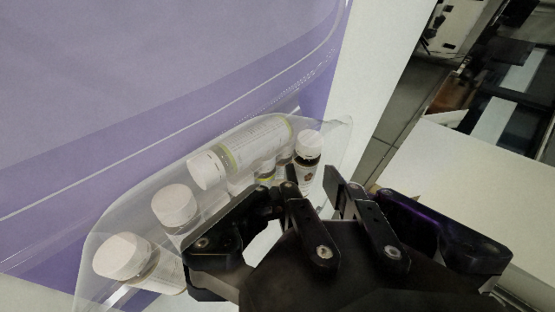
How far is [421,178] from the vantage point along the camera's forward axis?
4.587 ft

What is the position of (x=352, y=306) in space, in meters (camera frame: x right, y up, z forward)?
(0.015, -0.030, 0.038)

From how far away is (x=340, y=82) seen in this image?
0.775 ft

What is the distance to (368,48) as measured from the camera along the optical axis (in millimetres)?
246

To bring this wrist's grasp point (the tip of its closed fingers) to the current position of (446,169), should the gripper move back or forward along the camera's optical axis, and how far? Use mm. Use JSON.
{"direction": "forward", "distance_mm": 1222}

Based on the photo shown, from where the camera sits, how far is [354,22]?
0.190 metres

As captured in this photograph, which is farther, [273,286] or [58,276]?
[58,276]

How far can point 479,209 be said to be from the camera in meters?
1.232

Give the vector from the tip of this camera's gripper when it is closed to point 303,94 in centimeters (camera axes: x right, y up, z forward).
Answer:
(-0.2, 7.6, 1.2)

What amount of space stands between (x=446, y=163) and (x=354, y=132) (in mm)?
1474

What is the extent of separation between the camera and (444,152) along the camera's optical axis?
1.453 meters

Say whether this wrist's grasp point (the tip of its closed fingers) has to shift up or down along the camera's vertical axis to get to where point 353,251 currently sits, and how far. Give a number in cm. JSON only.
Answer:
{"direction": "down", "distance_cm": 2.2}

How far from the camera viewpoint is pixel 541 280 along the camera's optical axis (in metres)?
1.019

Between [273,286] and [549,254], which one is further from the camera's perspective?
[549,254]

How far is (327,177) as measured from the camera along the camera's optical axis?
15.9 centimetres

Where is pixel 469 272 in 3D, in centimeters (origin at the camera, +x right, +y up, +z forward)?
(7.7, -4.7, 7.7)

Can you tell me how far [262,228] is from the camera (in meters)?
0.119

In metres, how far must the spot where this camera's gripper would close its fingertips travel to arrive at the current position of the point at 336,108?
0.140

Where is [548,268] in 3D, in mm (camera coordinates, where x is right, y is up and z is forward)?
(1470, -609, 1035)

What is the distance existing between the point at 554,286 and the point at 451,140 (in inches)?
37.15

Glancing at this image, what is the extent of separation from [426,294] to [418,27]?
0.497 m

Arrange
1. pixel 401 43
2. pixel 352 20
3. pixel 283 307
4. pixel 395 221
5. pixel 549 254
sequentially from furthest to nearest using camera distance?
pixel 549 254 > pixel 401 43 > pixel 352 20 > pixel 395 221 > pixel 283 307

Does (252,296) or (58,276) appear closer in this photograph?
(252,296)

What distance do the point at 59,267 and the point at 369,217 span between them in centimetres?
15.5

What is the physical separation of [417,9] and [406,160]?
4.683 feet

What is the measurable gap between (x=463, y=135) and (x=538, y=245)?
30.79 inches

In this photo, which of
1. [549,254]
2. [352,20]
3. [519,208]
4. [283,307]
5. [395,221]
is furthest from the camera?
[519,208]
